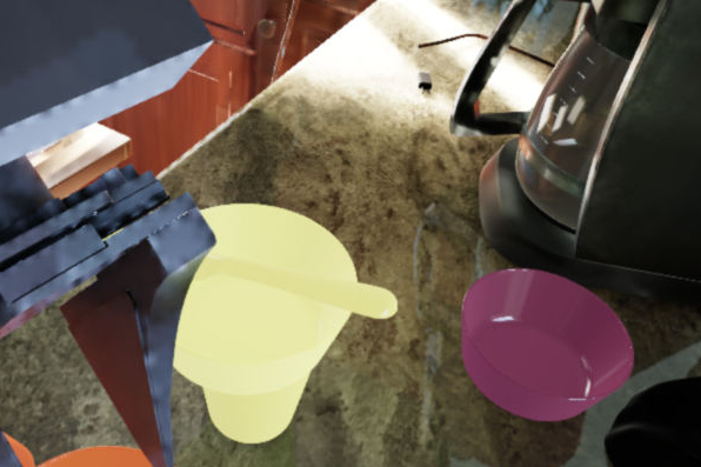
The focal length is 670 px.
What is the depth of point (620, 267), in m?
0.56
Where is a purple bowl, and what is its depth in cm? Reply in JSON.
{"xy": [559, 353], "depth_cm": 51.7}
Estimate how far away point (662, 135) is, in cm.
47.4
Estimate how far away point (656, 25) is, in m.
0.43
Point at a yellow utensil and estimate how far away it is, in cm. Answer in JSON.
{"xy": [382, 307], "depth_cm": 34.8}
